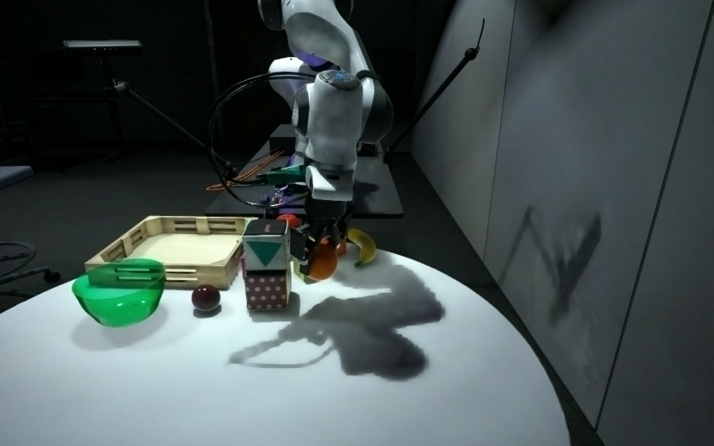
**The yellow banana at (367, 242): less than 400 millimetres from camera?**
no

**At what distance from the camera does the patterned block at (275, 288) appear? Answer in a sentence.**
The patterned block at (275, 288) sits about 816 millimetres away.

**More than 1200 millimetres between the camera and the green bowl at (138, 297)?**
no

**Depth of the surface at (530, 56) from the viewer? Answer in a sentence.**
That's 1920 millimetres.

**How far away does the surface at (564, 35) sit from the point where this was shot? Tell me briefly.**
About 1624 millimetres from the camera.

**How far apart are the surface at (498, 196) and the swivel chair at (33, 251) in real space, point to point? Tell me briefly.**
Approximately 2385 millimetres.

